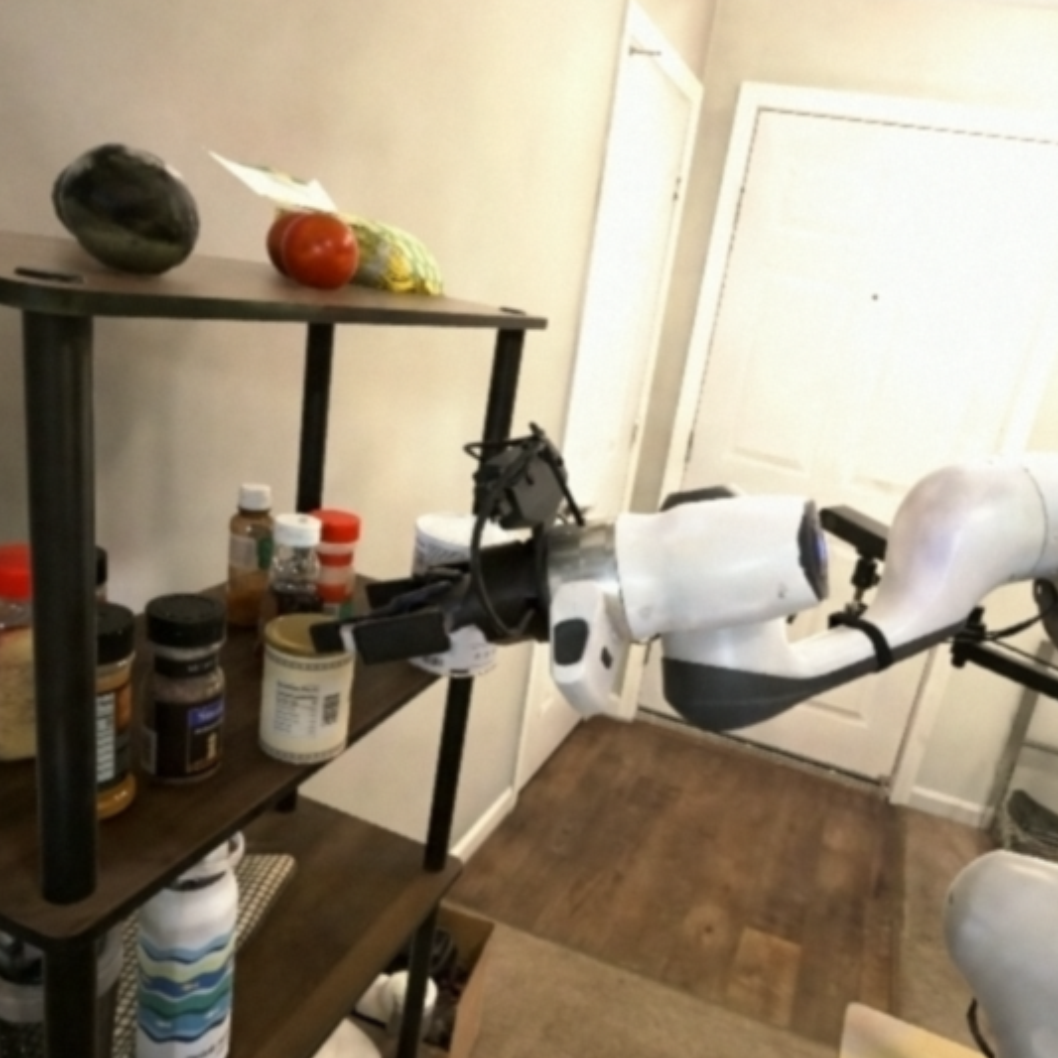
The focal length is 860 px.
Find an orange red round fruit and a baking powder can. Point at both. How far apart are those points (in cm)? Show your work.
Orange red round fruit: pixel (328, 264), depth: about 64.0 cm
Baking powder can: pixel (298, 683), depth: about 65.0 cm
Offset in the image plane: about 31.5 cm
Depth offset = 65.0 - 64.0 = 1.0 cm
Total distance = sqrt(offset in the image plane^2 + depth offset^2) = sqrt(31.5^2 + 1.0^2) = 31.5 cm
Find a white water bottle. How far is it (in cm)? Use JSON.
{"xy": [193, 945], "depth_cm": 71.0}
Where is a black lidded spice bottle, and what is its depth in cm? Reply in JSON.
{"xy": [191, 713], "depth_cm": 60.5}
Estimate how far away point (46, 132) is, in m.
0.765
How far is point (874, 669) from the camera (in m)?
0.666
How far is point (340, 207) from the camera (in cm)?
116.6
